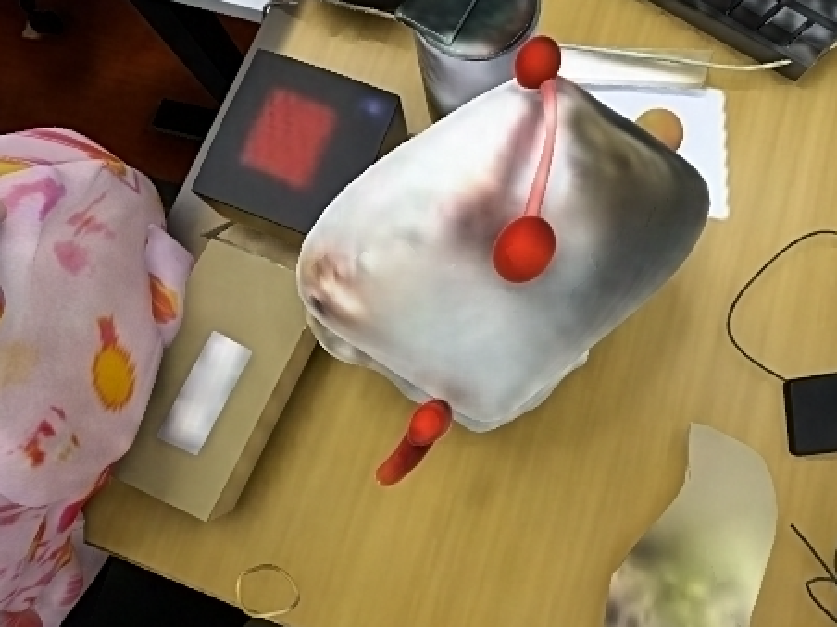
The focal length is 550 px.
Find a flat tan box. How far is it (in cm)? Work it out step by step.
Position in the image: (228, 339)
Opposite edges: (176, 506), (270, 259)
Span in the image = √((270 − 176)² + (506 − 259)²) = 264 px
Actual span ≈ 16.2 cm
Distance from the camera = focal length × actual span / span in the image = 550 × 16.2 / 264 = 33.8 cm
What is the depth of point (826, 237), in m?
0.416
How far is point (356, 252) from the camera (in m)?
0.223
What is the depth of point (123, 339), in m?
0.320
